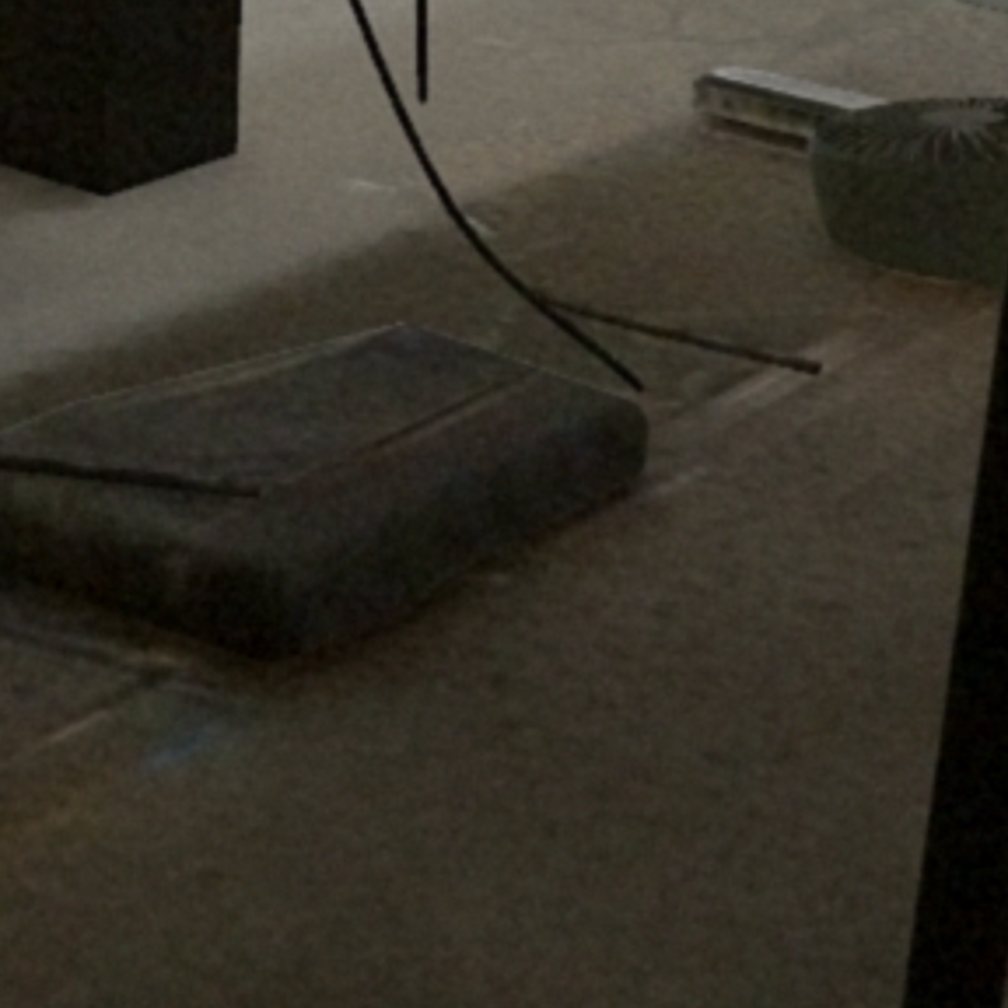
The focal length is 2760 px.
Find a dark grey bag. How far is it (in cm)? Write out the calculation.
Location: (432, 425)
Endpoints: (4, 575), (647, 419)
Span in pixels = √((647 - 4)² + (575 - 419)²) = 662 px
Real span ≈ 35.6 cm
Depth = focal length × real span / span in pixels = 2760 × 35.6 / 662 = 148.4 cm
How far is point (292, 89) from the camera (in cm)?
216.8
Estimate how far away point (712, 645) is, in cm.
133.1
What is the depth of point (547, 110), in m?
2.148
